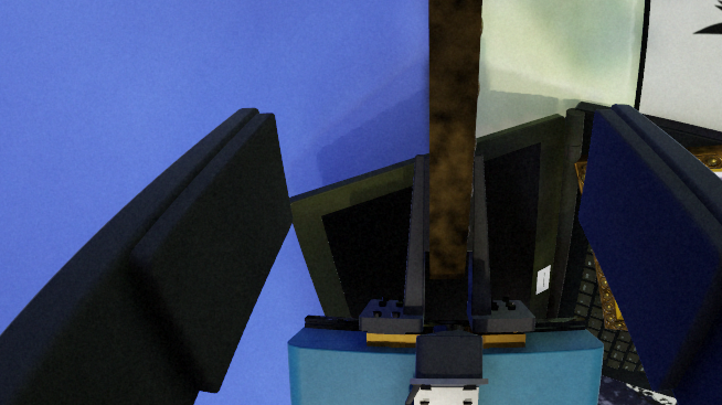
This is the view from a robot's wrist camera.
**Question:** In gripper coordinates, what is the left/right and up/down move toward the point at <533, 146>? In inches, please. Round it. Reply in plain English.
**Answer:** Aligning the claw with the point at <533, 146> in the end effector's frame takes 3 in to the right and 4 in down.

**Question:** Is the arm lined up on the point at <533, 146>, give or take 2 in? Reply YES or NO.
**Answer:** NO

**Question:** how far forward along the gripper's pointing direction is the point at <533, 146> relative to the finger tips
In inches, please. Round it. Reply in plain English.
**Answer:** The axial distance from the jaws to the point at <533, 146> is 10 in.

